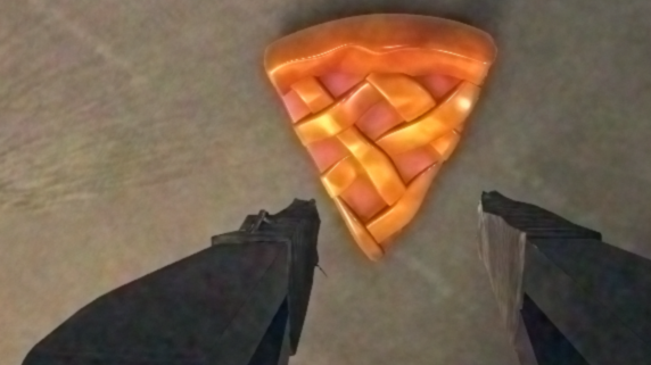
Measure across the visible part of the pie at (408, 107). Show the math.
Actual size ~ 5.3 cm
Opposite edges: (311, 159), (492, 63)
Apparent size = sqrt((492 - 311)**2 + (159 - 63)**2) = 205 px
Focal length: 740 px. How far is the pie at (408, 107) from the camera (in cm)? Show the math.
Distance = focal length * actual size / apparent size = 740 * 5.3 / 205 = 19.1 cm
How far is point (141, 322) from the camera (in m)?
0.087
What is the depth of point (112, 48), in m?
0.198
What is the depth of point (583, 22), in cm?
18.9
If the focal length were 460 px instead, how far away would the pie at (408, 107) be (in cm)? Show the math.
Distance = focal length * actual size / apparent size = 460 * 5.3 / 205 = 11.9 cm
